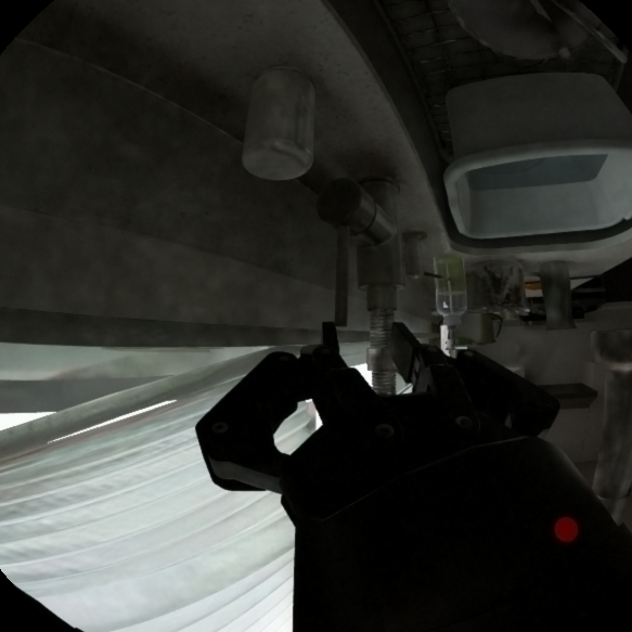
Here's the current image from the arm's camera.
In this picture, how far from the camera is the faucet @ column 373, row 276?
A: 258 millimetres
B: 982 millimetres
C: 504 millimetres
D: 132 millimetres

A: 258 millimetres

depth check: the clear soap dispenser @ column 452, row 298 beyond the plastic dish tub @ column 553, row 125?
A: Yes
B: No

A: Yes

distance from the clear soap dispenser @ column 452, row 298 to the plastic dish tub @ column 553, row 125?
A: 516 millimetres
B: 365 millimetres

B: 365 millimetres

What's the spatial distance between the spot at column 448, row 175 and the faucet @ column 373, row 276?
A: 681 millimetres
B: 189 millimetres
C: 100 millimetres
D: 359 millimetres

B: 189 millimetres

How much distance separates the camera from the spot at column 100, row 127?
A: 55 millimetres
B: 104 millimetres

B: 104 millimetres

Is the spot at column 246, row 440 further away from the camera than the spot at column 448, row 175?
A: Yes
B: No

B: No

